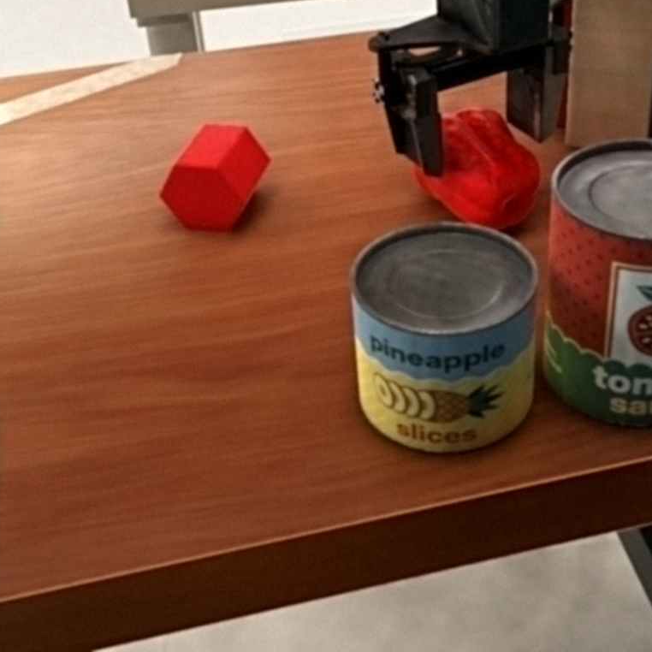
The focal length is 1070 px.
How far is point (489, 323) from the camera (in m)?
0.353
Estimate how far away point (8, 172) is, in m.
0.568
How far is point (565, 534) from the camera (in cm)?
39.7
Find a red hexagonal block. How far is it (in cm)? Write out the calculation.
Location: (194, 196)
Endpoints: (184, 227), (244, 125)
Size in the image = sqrt((244 - 184)^2 + (227 - 125)^2) = 118 px
Physical size ≈ 5.7 cm
Depth = focal length * physical size / size in the image = 1070 * 5.7 / 118 = 51.7 cm
